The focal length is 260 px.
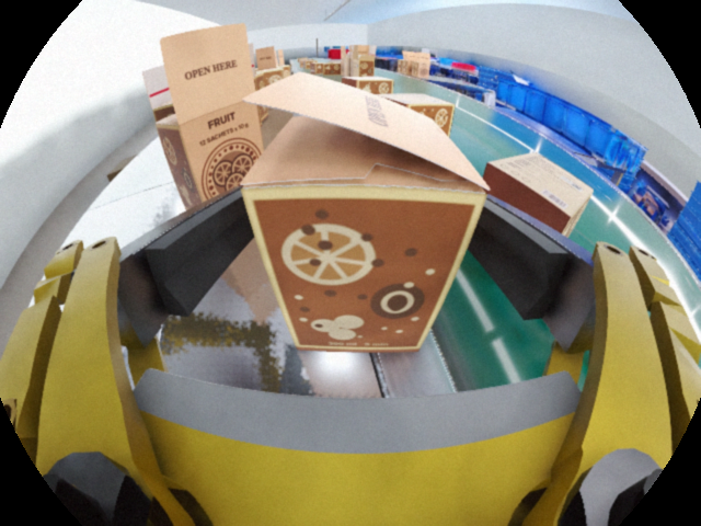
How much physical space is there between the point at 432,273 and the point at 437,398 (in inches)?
2.89

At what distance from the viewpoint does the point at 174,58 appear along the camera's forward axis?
10.7 cm

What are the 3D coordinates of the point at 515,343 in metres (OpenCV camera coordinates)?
(0.108, 0.053, 0.140)

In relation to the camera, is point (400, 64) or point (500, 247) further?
point (400, 64)

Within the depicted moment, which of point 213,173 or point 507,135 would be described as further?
point 507,135

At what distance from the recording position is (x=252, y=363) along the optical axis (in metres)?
0.13

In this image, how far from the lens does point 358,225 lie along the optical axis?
7.4 centimetres

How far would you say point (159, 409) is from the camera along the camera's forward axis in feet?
0.05

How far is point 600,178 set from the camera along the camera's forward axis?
1.265 ft

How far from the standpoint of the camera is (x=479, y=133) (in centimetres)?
44.9

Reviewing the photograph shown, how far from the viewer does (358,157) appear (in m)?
0.07

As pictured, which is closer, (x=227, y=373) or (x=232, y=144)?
(x=227, y=373)

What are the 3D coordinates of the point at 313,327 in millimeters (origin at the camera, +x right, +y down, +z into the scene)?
(-17, 30, 119)

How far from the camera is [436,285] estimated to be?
0.09 m

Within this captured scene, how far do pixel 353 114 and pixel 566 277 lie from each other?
0.233 ft

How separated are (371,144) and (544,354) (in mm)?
169

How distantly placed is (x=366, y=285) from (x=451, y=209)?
0.04 meters
